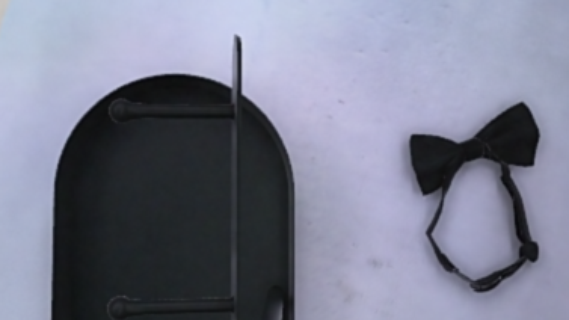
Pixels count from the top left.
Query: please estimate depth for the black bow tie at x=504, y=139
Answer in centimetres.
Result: roughly 38.2 centimetres
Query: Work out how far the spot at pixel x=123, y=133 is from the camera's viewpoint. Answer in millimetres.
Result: roughly 349 millimetres
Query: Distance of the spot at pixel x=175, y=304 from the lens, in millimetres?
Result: roughly 160 millimetres
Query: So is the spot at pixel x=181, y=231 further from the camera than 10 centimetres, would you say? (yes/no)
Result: yes
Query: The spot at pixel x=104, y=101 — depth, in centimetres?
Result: roughly 32.7 centimetres
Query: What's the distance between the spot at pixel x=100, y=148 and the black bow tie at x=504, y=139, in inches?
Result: roughly 11.8 inches
